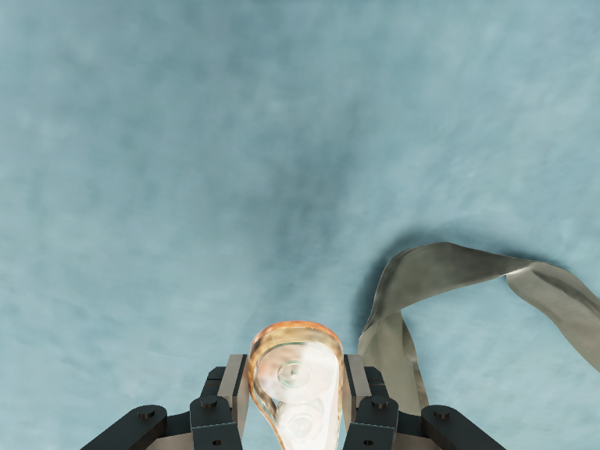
What's the camera depth reading for the spot at [316, 325]?
21.2 centimetres
Need depth of the spot at [566, 328] from the camera.
28.1 centimetres
Which of the spot at [554, 266] and the spot at [416, 431] is the camera farther from?
the spot at [554, 266]
hey which is further back, the spot at [162, 423] or the spot at [563, 275]
the spot at [563, 275]
does the camera sit more than 10 centimetres from the spot at [565, 276]
yes
How far from the spot at [563, 275] is the spot at [416, 431]?
13.8 centimetres
